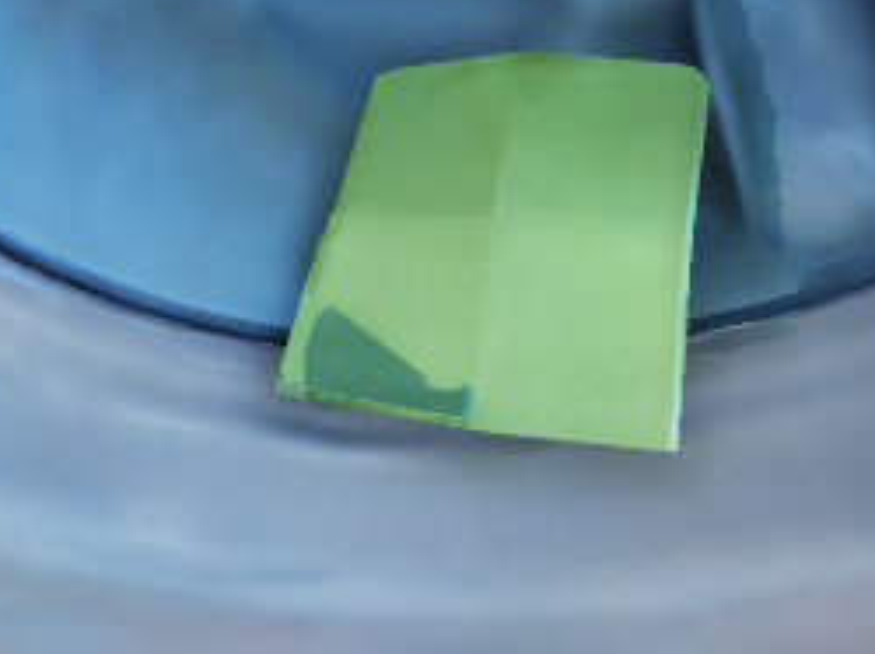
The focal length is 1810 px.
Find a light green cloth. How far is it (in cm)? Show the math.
Position in the image: (470, 169)
Endpoints: (476, 429), (511, 52)
Size in the image = √((511 − 476)² + (429 − 52)²) = 379 px
Physical size ≈ 7.0 cm
Distance = focal length × physical size / size in the image = 1810 × 7.0 / 379 = 33.4 cm
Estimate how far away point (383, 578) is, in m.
0.32
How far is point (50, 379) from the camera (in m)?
0.32
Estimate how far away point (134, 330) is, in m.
0.32
